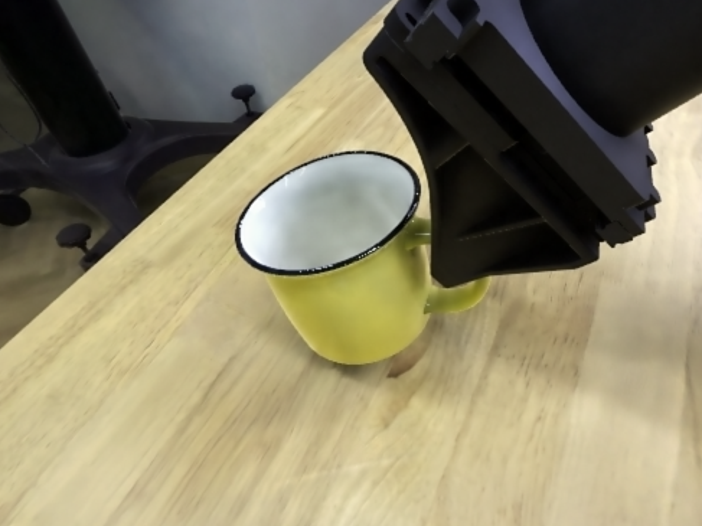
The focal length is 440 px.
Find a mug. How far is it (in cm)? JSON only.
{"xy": [342, 222], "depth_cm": 27.8}
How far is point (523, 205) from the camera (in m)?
0.157
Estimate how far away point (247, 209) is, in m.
0.236
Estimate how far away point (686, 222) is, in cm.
31.9
